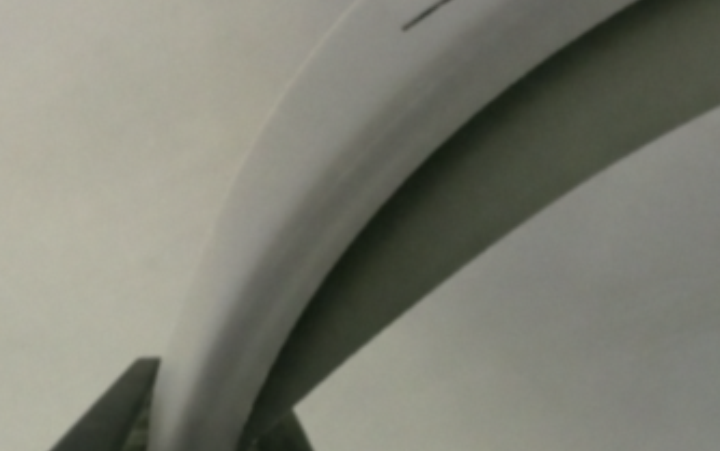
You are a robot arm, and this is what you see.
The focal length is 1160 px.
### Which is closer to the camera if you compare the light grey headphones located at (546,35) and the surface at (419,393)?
The light grey headphones located at (546,35)

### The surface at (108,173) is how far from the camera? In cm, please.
26.7 cm

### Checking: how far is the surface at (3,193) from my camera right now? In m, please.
0.273 m

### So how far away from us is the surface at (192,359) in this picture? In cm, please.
10.2 cm

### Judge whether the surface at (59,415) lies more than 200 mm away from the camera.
Yes

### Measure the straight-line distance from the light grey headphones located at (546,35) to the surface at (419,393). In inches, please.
8.3 in

